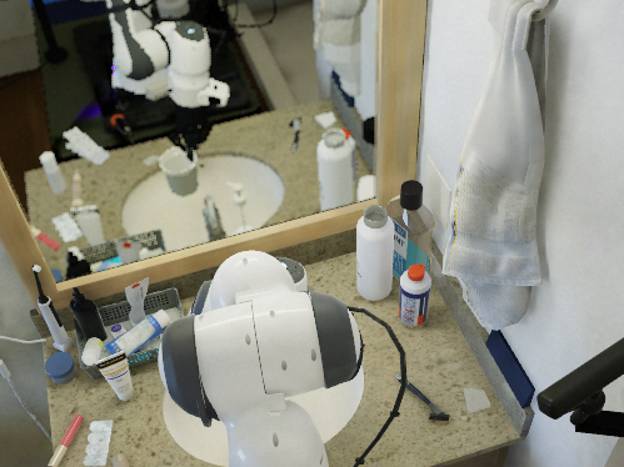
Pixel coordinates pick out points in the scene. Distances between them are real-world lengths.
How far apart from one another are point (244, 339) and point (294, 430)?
10.6 centimetres

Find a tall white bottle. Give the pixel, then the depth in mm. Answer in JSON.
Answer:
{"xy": [368, 264], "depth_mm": 1653}

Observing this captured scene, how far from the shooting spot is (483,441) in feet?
4.944

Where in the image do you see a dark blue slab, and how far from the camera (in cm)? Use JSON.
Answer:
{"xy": [515, 373], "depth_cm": 146.1}

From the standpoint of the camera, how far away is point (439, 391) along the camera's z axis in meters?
1.584

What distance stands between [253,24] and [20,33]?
0.381 meters

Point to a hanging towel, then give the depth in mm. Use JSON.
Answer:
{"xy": [484, 194], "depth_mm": 1230}

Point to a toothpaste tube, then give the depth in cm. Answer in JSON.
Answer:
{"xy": [138, 305], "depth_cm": 167.1}

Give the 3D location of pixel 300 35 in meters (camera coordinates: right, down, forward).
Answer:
(-0.020, -0.352, 1.387)

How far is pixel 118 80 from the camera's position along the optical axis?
133.4cm

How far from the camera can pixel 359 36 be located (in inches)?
56.27

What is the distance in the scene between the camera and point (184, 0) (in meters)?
1.269

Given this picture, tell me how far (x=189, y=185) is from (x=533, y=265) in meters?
0.688

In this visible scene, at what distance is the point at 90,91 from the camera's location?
1333 millimetres

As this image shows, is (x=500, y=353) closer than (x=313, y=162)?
Yes

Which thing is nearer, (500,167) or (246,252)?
(246,252)

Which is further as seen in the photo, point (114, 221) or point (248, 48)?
point (114, 221)

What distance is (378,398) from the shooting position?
5.181 ft

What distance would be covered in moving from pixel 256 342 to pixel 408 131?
0.913 m

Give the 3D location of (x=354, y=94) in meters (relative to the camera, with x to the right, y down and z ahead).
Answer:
(0.083, -0.271, 1.521)

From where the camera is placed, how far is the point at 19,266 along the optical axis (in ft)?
5.068
